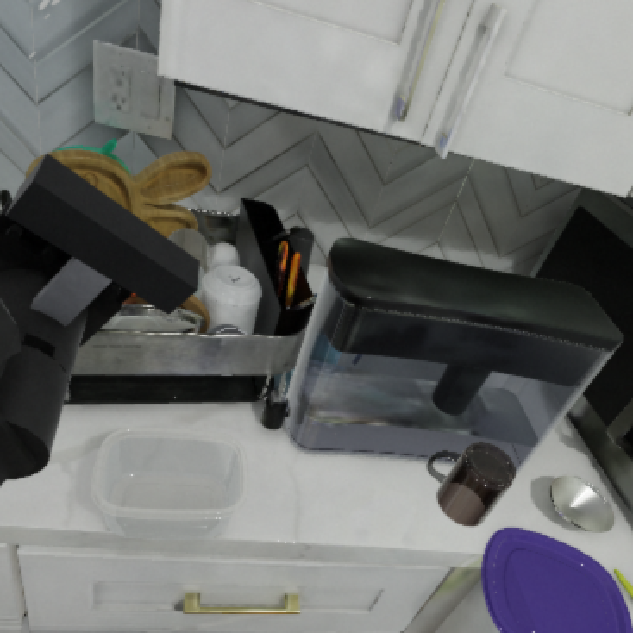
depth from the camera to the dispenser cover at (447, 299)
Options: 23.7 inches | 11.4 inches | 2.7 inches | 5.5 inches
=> 23.7 inches
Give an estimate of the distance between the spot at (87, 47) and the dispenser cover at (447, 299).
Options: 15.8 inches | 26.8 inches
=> 26.8 inches
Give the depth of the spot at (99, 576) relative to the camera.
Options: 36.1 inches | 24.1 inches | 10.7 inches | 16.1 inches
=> 24.1 inches
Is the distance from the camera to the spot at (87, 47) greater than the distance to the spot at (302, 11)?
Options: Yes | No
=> Yes
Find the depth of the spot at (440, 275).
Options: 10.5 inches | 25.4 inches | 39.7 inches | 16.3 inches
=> 25.4 inches
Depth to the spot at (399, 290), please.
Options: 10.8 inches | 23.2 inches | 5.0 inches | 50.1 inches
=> 23.2 inches
